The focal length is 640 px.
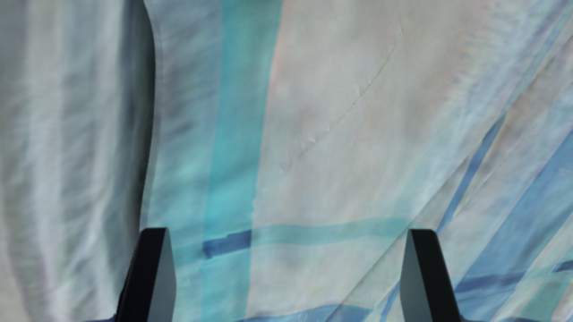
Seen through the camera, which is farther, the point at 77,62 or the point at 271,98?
the point at 271,98

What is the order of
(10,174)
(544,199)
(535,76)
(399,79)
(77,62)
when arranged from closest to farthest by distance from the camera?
1. (77,62)
2. (10,174)
3. (399,79)
4. (535,76)
5. (544,199)

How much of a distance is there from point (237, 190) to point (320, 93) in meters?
0.054

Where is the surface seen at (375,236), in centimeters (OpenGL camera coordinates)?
(4.6, -3.9, -33.3)

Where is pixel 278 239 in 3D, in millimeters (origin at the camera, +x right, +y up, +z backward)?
(-4, -36, -296)

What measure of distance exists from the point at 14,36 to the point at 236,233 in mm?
134

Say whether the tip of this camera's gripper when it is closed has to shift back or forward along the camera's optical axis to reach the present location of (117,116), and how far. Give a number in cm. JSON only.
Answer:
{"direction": "forward", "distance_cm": 5.7}

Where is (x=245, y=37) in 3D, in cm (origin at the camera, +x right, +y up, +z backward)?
(-1.3, 4.0, -20.7)

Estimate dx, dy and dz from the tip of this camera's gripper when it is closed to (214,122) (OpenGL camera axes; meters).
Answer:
(-0.026, 0.034, -0.067)

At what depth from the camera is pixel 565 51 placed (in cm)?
29.2

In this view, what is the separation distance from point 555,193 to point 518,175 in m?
0.051

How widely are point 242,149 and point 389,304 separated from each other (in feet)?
0.631

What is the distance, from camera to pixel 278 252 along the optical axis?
0.304 meters

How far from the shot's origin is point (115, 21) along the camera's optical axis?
0.620 ft

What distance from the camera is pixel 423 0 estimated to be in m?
0.231

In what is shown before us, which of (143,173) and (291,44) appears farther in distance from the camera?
(143,173)

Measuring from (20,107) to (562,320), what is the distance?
18.38 inches

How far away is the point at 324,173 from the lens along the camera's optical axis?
266 mm

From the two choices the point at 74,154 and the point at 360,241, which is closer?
the point at 74,154

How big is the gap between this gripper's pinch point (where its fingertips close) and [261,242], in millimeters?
136

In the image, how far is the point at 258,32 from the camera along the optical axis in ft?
0.678

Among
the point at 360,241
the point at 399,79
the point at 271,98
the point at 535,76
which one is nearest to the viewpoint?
the point at 271,98

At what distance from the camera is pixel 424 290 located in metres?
0.132

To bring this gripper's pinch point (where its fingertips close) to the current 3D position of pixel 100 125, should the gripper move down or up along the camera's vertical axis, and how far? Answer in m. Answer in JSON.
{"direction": "up", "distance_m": 0.033}

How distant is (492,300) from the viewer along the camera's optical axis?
46.2cm

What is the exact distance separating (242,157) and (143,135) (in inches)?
1.50

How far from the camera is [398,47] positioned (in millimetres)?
239
